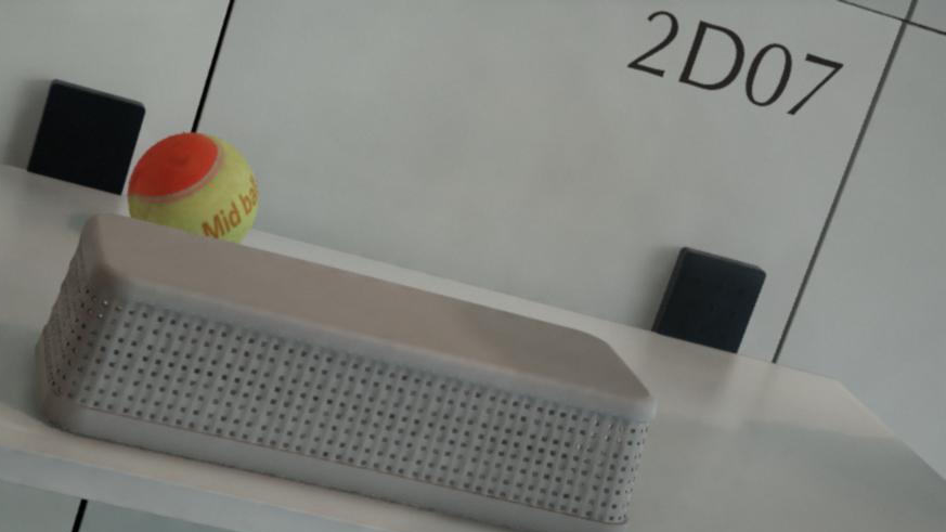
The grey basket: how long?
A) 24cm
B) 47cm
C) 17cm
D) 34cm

A) 24cm

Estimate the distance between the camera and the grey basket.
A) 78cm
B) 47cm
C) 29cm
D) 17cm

A) 78cm

